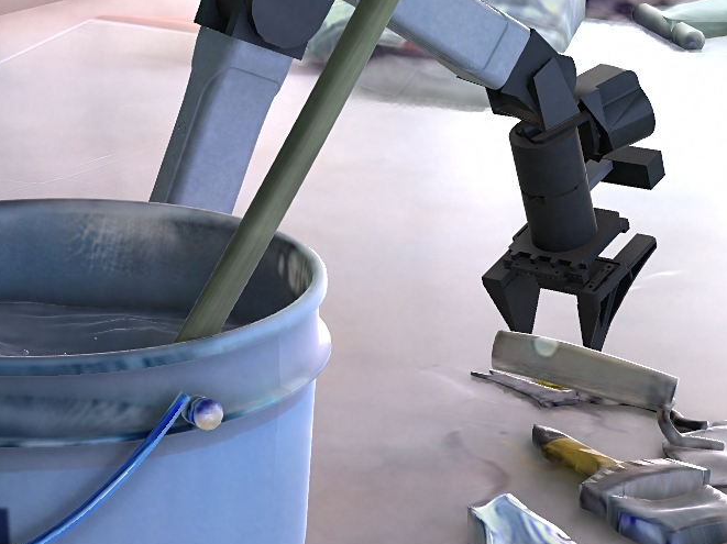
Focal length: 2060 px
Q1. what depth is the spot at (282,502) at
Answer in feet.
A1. 3.4 ft

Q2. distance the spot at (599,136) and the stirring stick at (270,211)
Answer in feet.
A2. 2.7 ft

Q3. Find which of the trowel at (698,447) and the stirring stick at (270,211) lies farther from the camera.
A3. the trowel

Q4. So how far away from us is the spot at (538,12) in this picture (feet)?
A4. 10.2 ft

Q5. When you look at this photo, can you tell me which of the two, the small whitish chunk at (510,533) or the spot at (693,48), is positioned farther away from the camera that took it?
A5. the spot at (693,48)

